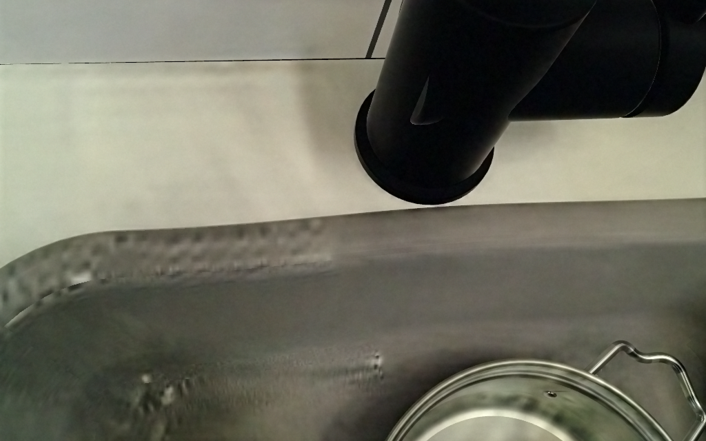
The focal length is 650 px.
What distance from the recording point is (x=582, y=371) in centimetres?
18.8

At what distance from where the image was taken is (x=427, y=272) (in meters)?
0.163

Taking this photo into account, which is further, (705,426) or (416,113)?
(705,426)

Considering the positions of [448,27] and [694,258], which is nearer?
[448,27]

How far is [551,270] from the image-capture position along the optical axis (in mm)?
173

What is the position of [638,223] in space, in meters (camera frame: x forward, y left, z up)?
(0.164, -0.072, -0.001)

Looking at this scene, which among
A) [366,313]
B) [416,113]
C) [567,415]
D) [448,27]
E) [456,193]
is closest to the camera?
[448,27]

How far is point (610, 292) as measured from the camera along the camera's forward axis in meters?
0.193

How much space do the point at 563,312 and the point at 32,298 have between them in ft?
0.499

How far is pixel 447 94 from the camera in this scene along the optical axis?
0.125 meters

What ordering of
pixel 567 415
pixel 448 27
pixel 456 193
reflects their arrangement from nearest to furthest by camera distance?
pixel 448 27 → pixel 456 193 → pixel 567 415

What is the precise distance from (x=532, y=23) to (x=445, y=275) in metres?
0.077

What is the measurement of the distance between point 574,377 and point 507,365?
0.071ft

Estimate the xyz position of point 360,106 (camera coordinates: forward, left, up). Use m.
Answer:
(0.168, -0.002, 0.030)

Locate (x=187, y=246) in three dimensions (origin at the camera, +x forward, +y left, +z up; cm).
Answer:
(14.5, 3.7, -0.6)

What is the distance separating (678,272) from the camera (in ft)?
0.607

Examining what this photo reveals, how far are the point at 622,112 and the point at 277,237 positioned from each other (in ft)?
0.264

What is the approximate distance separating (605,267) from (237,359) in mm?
109

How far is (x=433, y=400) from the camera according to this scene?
7.23 inches

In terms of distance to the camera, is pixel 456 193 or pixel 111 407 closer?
pixel 456 193

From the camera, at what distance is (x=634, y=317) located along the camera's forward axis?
21.6 centimetres

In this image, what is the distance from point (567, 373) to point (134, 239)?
12.7cm

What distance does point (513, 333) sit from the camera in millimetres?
212
